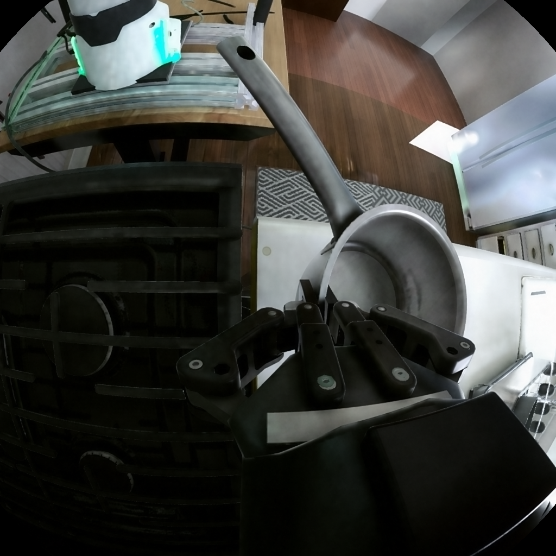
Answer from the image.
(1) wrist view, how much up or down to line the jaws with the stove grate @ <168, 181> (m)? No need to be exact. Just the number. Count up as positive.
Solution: +0.08
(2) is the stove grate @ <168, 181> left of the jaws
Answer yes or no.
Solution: yes
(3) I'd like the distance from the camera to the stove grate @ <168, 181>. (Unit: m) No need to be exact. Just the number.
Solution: 0.21
